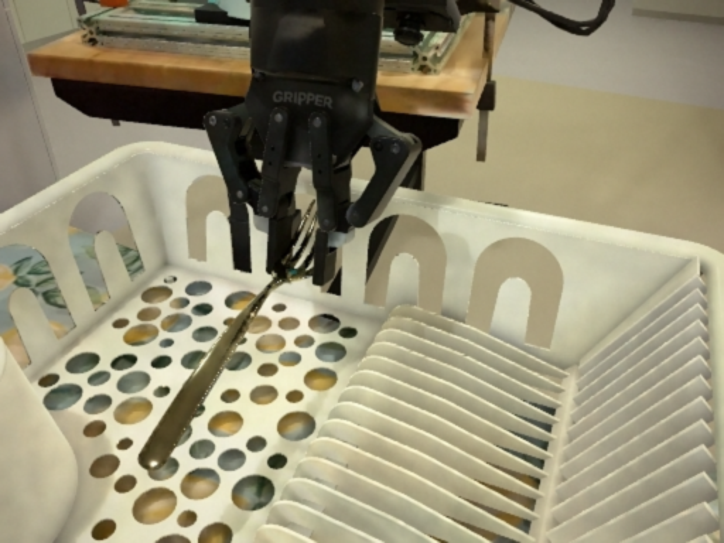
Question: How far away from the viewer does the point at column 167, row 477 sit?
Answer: around 387 millimetres

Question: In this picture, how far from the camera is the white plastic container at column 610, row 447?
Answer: around 341 millimetres

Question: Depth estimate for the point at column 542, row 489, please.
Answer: around 365 millimetres

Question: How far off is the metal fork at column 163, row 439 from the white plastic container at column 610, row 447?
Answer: around 230 millimetres

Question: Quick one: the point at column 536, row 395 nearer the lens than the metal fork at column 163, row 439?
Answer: no

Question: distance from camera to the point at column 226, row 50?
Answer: around 837 millimetres

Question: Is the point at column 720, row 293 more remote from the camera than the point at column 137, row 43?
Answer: no

